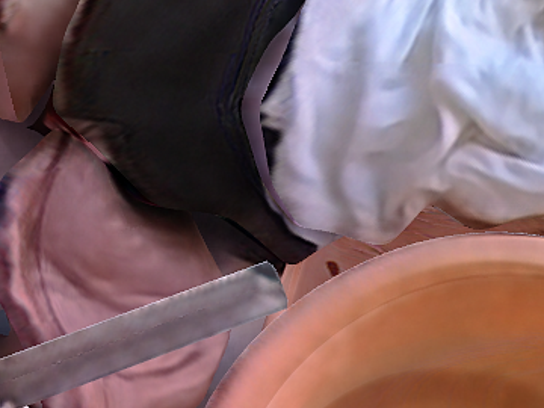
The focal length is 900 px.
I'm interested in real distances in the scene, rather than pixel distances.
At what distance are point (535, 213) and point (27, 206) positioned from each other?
0.260 meters

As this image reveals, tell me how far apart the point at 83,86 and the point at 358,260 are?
0.836 feet

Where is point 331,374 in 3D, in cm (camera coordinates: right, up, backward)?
(3.2, -9.1, -48.3)

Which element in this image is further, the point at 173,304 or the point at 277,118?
the point at 277,118

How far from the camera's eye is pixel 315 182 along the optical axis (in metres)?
0.433

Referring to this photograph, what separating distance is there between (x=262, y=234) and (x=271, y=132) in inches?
2.21

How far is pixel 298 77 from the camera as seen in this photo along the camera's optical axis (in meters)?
0.412

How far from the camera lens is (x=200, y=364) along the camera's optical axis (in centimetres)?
40.3

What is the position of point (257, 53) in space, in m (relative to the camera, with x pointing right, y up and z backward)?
(-0.007, 0.073, -0.435)

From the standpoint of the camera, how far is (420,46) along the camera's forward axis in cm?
43.6

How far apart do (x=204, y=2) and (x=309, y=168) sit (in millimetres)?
91

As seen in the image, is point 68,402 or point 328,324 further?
point 328,324

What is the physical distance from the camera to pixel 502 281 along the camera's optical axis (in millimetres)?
450

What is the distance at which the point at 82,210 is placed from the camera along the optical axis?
0.415m

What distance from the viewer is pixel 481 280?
446 mm

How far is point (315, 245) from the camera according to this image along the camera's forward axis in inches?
18.00

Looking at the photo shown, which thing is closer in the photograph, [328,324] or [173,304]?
[173,304]
